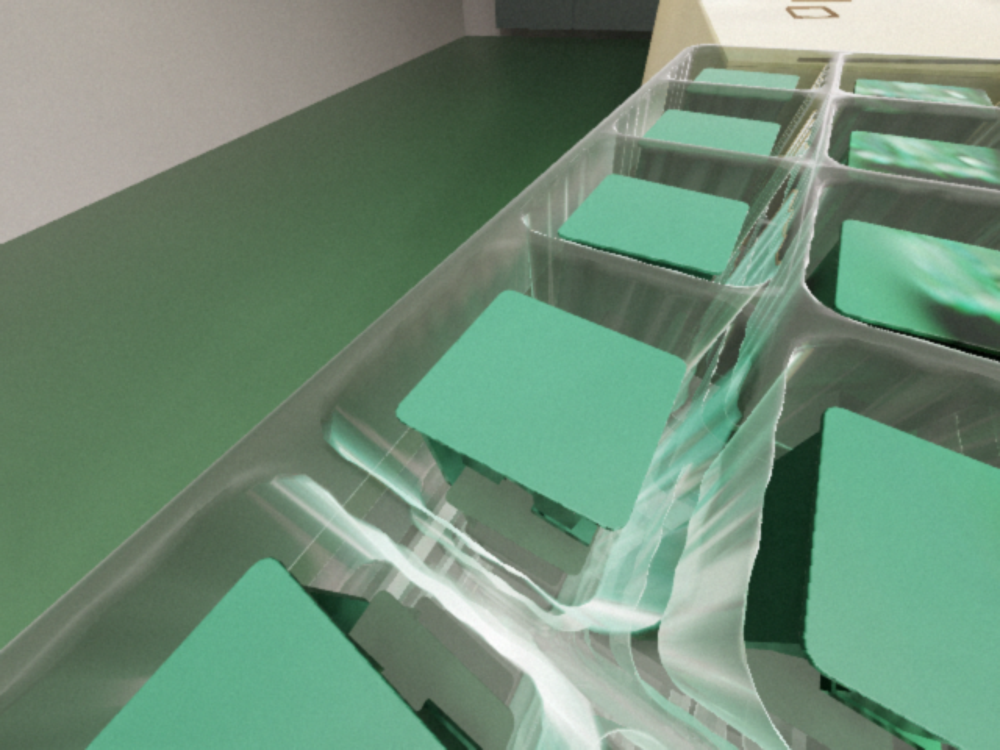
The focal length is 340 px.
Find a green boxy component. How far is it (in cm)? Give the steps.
Position in the image: (597, 435)
Endpoints: (431, 369), (651, 459)
Apparent span = sqrt((651 - 431)^2 + (459 - 369)^2) = 238 px
Physical span: about 5.8 cm
Depth = focal length * physical span / apparent span = 340 * 5.8 / 238 = 8.3 cm
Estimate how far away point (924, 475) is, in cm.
7.0
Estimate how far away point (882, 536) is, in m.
0.064
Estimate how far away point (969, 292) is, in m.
0.099
